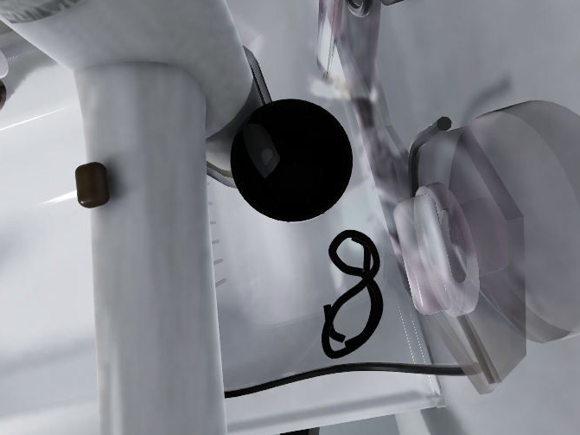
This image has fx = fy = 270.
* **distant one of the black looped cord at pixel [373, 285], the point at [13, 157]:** The point at [13, 157]
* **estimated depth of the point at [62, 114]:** 0.34 m
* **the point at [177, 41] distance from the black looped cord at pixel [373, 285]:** 0.14 m
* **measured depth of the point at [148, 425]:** 0.09 m
